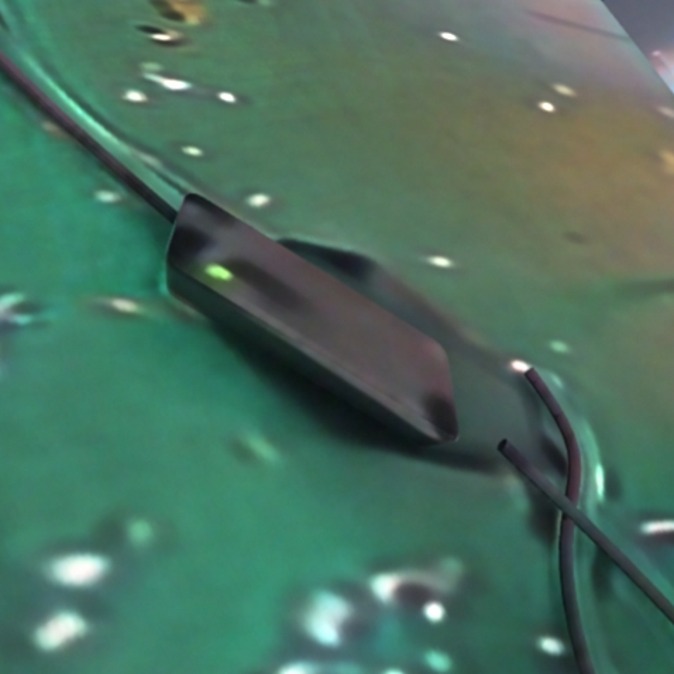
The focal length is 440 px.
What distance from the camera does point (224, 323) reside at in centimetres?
20.2

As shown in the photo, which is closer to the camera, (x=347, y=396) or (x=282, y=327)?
(x=282, y=327)

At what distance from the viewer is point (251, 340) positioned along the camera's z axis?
0.671 feet

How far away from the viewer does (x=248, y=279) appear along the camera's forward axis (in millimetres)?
185

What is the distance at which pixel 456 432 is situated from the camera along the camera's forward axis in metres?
0.196

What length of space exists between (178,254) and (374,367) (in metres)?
0.093

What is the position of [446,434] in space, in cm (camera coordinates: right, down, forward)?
(4.8, 4.3, 19.5)

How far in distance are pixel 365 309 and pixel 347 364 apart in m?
0.028

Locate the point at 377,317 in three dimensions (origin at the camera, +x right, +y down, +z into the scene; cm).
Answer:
(1.8, -0.9, 20.0)

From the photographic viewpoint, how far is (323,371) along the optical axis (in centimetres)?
19.6

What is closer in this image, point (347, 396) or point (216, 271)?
point (216, 271)

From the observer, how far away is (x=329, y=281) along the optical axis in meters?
0.198

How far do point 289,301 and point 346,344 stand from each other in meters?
0.031

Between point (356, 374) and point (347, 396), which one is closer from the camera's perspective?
point (356, 374)

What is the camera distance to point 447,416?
0.642 ft

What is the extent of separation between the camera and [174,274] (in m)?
0.182

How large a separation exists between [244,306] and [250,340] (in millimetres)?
27
